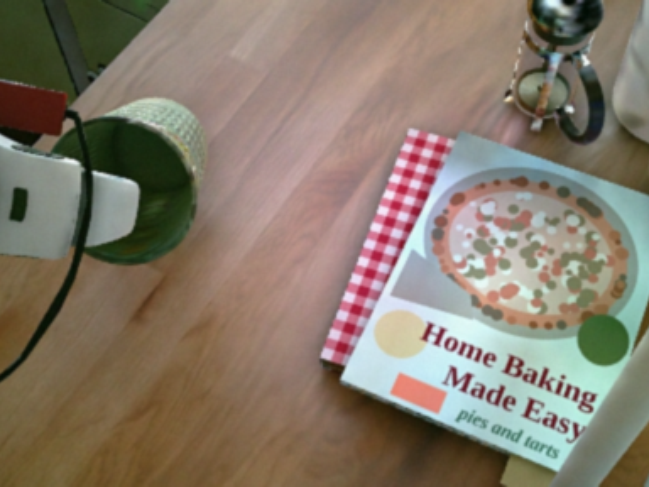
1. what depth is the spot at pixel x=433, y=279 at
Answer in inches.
32.7 inches
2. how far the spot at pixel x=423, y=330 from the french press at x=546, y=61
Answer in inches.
10.9 inches
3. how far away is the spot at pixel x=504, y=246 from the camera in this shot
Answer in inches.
33.3 inches
